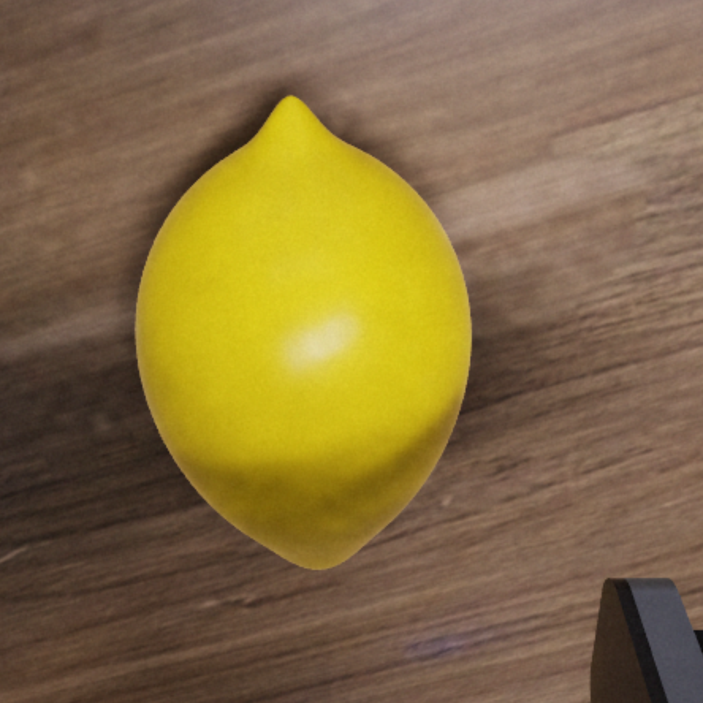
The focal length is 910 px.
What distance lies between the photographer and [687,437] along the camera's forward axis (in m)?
0.212

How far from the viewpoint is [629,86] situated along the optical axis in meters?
0.171

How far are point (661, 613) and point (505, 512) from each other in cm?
13.0

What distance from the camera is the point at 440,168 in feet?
0.591

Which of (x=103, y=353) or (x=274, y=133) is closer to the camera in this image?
(x=274, y=133)

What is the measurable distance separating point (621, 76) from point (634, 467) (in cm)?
9.4

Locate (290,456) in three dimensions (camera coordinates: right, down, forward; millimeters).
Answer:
(-9, 16, 143)

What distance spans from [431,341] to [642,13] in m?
0.076

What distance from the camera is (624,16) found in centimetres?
16.4

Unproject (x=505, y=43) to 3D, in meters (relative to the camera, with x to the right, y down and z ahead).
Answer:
(0.029, -0.058, 0.167)

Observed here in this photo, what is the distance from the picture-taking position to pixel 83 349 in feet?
0.670

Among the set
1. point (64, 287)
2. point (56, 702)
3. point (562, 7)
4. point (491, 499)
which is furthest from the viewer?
point (56, 702)

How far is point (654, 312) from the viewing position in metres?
0.196

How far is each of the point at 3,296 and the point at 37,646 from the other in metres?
0.106

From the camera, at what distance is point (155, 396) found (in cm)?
15.1

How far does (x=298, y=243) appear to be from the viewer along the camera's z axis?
13.6cm

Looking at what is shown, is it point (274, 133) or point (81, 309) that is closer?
point (274, 133)
